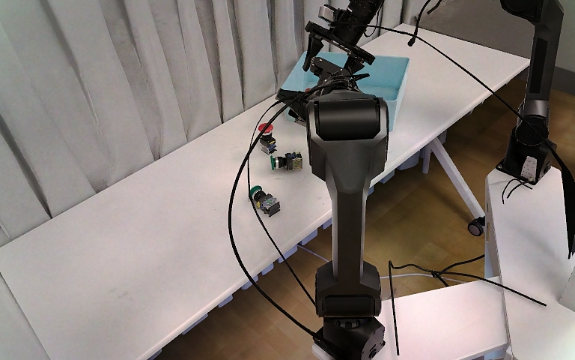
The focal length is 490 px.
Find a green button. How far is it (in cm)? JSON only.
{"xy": [289, 160], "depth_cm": 120.1}
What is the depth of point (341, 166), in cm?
57.0
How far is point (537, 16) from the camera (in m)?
0.855
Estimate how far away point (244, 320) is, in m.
1.751
